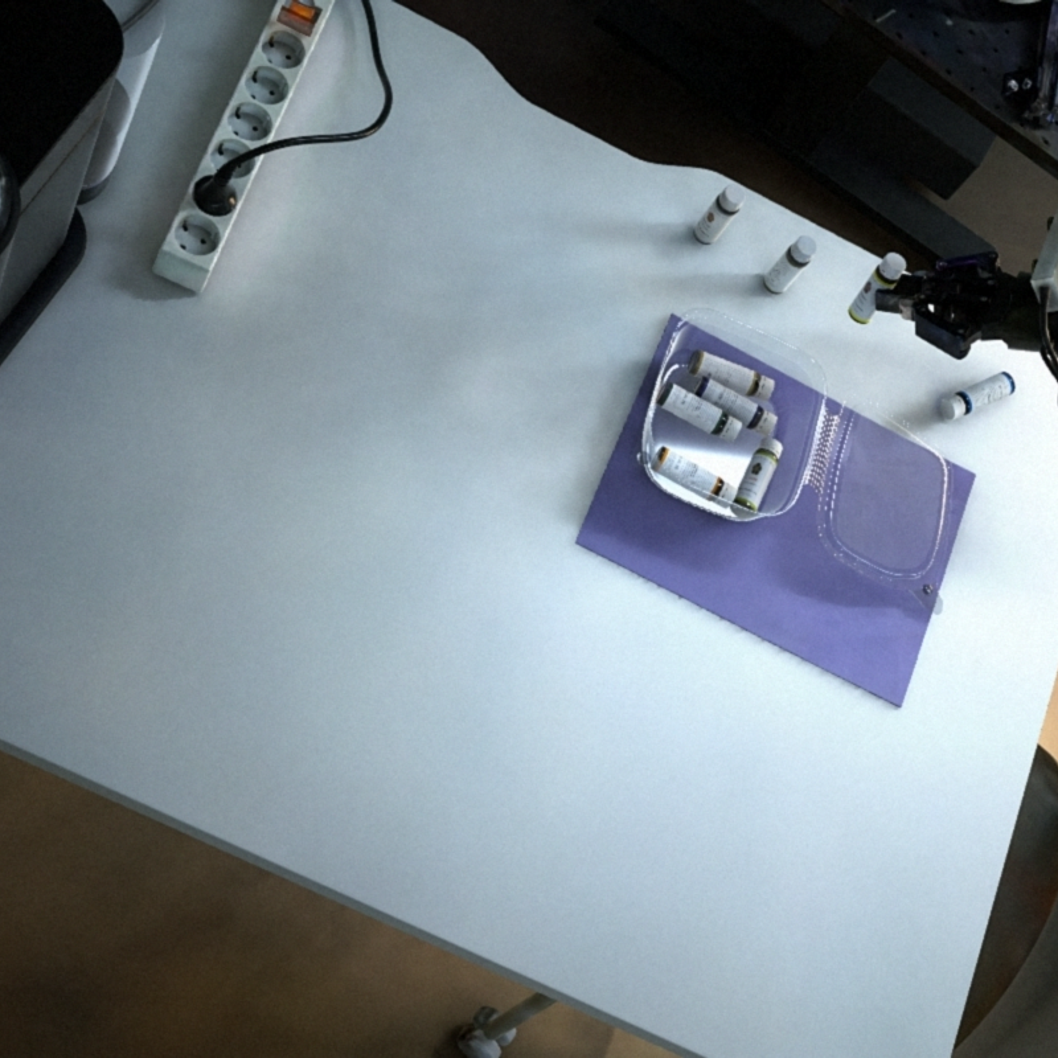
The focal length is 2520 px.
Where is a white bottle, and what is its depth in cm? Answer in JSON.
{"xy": [691, 410], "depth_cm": 225.4}
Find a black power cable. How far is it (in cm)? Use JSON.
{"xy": [373, 36], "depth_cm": 227.9}
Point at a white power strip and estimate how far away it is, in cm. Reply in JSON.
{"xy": [257, 123], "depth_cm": 219.7}
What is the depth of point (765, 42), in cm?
329.7
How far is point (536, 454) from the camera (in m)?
2.21
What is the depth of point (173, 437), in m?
2.08
